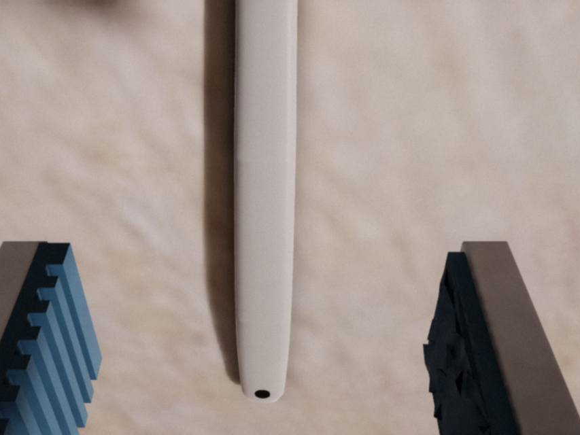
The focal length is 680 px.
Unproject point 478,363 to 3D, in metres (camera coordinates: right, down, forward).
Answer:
(0.021, 0.016, 0.076)

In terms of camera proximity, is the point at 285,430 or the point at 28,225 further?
the point at 285,430

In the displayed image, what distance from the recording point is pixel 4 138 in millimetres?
139

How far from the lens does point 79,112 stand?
0.135 meters

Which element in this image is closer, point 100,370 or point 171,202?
point 171,202

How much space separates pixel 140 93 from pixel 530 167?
0.083 meters

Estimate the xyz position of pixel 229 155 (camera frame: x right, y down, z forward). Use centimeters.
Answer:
(-1.3, -1.3, 14.3)

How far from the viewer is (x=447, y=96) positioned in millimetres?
134

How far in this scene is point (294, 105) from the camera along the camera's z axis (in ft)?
0.419

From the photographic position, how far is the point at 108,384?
195 millimetres

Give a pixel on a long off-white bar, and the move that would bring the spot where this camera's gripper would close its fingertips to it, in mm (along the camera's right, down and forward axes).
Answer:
(270, 43), offset (1, -43, 23)

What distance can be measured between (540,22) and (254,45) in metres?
0.053

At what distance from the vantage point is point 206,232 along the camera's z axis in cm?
15.7

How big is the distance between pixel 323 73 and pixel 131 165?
0.046 m

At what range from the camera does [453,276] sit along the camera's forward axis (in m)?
0.086

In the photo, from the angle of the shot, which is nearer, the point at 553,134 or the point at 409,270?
the point at 553,134

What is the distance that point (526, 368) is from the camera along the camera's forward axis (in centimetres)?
7.4
